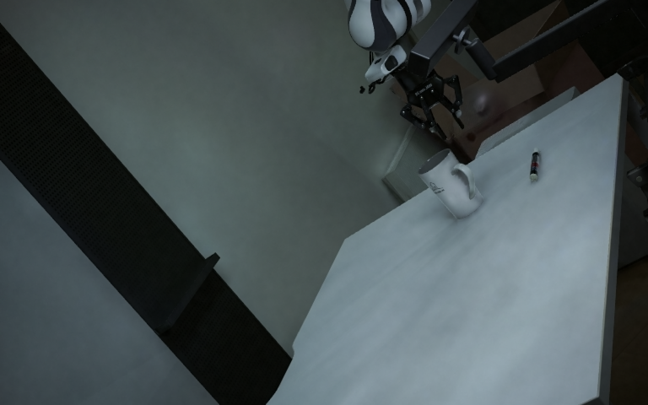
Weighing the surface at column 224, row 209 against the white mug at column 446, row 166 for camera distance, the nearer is the white mug at column 446, row 166.
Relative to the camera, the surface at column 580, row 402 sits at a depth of 145 cm.
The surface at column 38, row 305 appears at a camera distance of 233 cm.
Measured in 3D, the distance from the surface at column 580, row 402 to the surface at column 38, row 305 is 126 cm.
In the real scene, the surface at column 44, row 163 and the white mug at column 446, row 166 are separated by 90 cm, point to point.
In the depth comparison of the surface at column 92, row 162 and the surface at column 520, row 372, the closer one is the surface at column 520, row 372.
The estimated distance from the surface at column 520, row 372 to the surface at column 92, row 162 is 137 cm.
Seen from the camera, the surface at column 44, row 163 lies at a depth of 255 cm.
